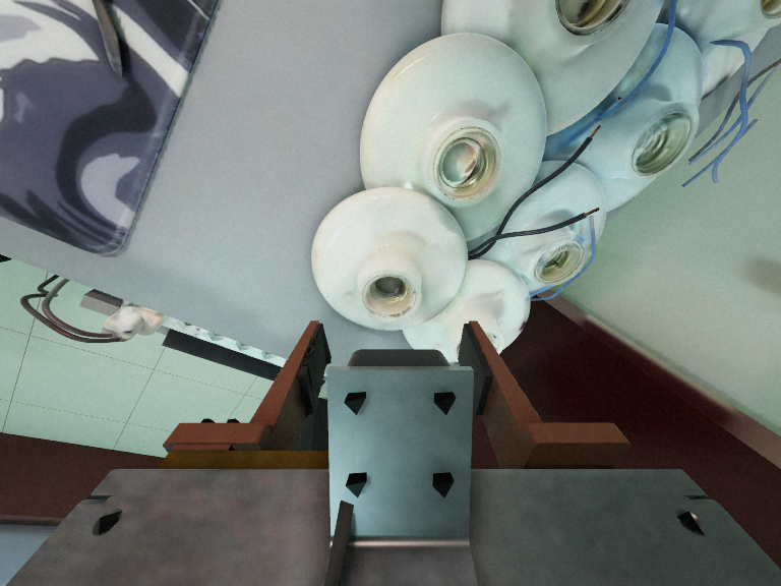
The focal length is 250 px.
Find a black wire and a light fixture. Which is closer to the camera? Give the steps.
Black wire: pixel (508, 216), depth ≈ 20.5 cm
Light fixture: pixel (482, 175), depth ≈ 17.2 cm
Comparison: 17.2 < 20.5
Answer: light fixture
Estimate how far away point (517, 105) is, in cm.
17.2
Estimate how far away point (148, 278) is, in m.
0.212
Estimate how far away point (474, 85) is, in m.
0.166
